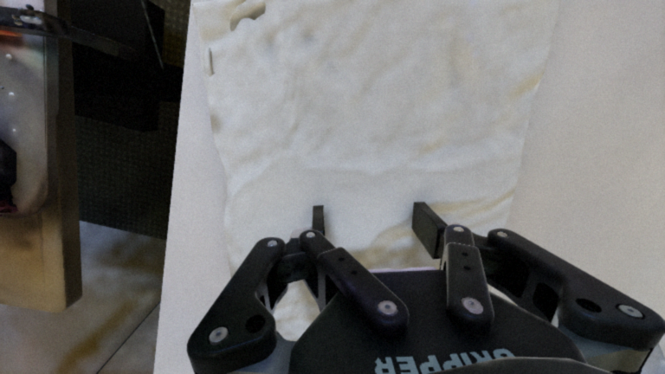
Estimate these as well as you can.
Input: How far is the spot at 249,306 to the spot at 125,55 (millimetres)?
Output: Straight line: 430mm.
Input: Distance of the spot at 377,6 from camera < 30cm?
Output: Yes
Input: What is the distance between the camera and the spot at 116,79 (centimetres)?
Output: The camera is 39.0cm from the spot at 116,79.
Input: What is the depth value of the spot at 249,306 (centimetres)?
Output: Roughly 7.7cm from the viewpoint.
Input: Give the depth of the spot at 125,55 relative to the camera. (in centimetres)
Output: Around 33.2cm.
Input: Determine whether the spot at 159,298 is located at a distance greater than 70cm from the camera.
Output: Yes
